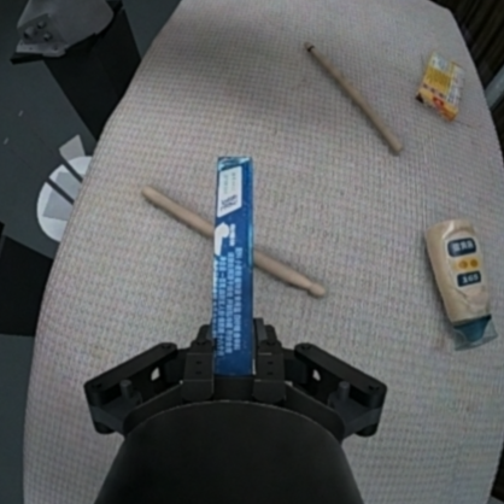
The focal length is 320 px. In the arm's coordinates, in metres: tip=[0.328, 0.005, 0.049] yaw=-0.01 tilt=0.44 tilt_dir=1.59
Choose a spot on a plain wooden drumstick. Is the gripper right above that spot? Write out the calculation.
Plain wooden drumstick: at (204, 226)
Spot straight below the gripper: (239, 335)
Offset right in the image ~ -0.038 m
Offset up in the image ~ 0.115 m
Image right, in the arm's axes = (cos(yaw), sin(yaw)) = (cos(-0.01), sin(-0.01)) = (1.000, -0.010)
Image up, in the arm's axes = (-sin(yaw), cos(yaw)) = (0.010, 1.000)
Move = offset right * image right + offset up * image up = -0.038 * (1.000, -0.010) + 0.115 * (0.010, 1.000) = (-0.037, 0.115) m
Target = tip + move = (0.328, 0.005) + (-0.037, 0.115) = (0.291, 0.120) m
Length of the move = sqrt((-0.037)**2 + 0.115**2) = 0.121 m
Lined up (within 0.02 m)? 0.121 >= 0.02, so no
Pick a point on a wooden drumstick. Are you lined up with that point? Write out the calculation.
Wooden drumstick: at (370, 113)
Spot straight below the gripper: (239, 335)
Offset right in the image ~ 0.178 m
Offset up in the image ~ 0.279 m
Image right, in the arm's axes = (cos(yaw), sin(yaw)) = (cos(-0.01), sin(-0.01)) = (1.000, -0.010)
Image up, in the arm's axes = (-sin(yaw), cos(yaw)) = (0.010, 1.000)
Move = offset right * image right + offset up * image up = 0.178 * (1.000, -0.010) + 0.279 * (0.010, 1.000) = (0.181, 0.277) m
Target = tip + move = (0.328, 0.005) + (0.181, 0.277) = (0.509, 0.282) m
Length of the move = sqrt(0.181**2 + 0.277**2) = 0.331 m
Lined up (within 0.02 m)? 0.331 >= 0.02, so no
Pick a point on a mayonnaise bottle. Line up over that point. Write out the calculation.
Mayonnaise bottle: at (464, 285)
Spot straight below the gripper: (239, 335)
Offset right in the image ~ 0.246 m
Offset up in the image ~ 0.036 m
Image right, in the arm's axes = (cos(yaw), sin(yaw)) = (cos(-0.01), sin(-0.01)) = (1.000, -0.010)
Image up, in the arm's axes = (-sin(yaw), cos(yaw)) = (0.010, 1.000)
Move = offset right * image right + offset up * image up = 0.246 * (1.000, -0.010) + 0.036 * (0.010, 1.000) = (0.246, 0.034) m
Target = tip + move = (0.328, 0.005) + (0.246, 0.034) = (0.574, 0.039) m
Length of the move = sqrt(0.246**2 + 0.034**2) = 0.248 m
Already lined up (within 0.02 m)? 0.248 >= 0.02, so no
